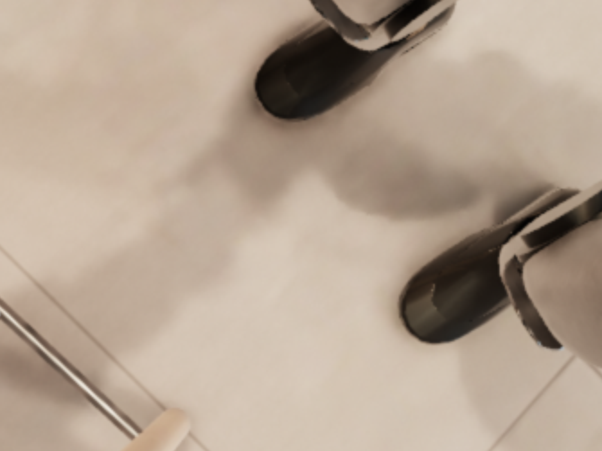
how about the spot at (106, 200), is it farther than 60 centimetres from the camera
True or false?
true
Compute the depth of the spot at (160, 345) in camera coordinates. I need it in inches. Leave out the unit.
39.7
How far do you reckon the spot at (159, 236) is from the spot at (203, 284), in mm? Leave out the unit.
58
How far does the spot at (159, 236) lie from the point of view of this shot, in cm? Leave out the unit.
101.5
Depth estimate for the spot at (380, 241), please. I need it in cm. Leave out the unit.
104.5
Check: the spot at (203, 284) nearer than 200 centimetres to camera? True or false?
true
